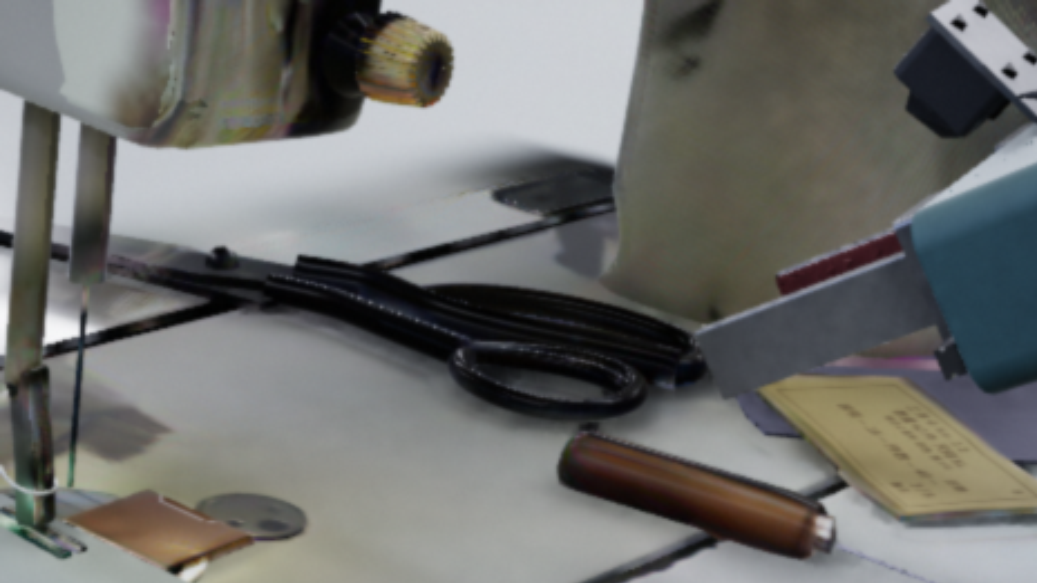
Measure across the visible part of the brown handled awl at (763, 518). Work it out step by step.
Real size ≈ 1.6 cm
Endpoints: (755, 549), (774, 485)
Size in pixels = √((774 − 755)² + (549 − 485)²) = 67 px
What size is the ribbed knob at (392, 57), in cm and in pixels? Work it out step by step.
Real size ≈ 2.0 cm
Endpoints: (357, 50), (451, 69)
Size in pixels = √((451 − 357)² + (69 − 50)²) = 96 px
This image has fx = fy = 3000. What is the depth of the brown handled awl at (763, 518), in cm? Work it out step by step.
Depth = focal length × real size / size in pixels = 3000 × 1.6 / 67 = 71.6 cm
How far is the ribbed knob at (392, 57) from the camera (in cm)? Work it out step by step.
Depth = focal length × real size / size in pixels = 3000 × 2.0 / 96 = 62.5 cm
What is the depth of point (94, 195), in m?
0.638
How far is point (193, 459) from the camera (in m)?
0.726
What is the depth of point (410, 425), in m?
0.766
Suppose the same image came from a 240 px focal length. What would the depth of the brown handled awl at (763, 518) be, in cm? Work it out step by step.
Depth = focal length × real size / size in pixels = 240 × 1.6 / 67 = 5.7 cm
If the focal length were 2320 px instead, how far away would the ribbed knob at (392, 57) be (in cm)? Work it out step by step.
Depth = focal length × real size / size in pixels = 2320 × 2.0 / 96 = 48.3 cm
